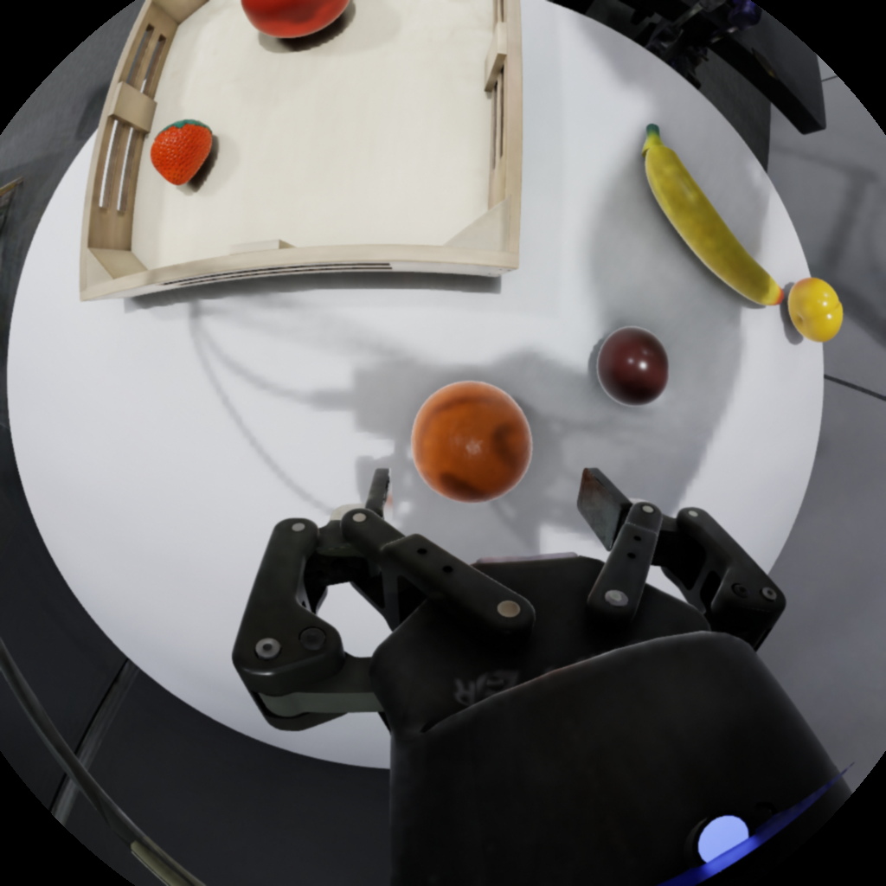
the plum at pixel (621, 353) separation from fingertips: 11.9 centimeters
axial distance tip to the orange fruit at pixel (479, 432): 2.0 centimeters
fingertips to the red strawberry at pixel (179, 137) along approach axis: 4.4 centimeters
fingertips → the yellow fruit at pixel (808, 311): 32.5 centimeters
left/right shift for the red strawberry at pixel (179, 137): 18.0 centimeters left
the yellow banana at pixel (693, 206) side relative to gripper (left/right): right
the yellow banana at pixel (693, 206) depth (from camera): 17.3 centimeters
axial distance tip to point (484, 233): 3.3 centimeters
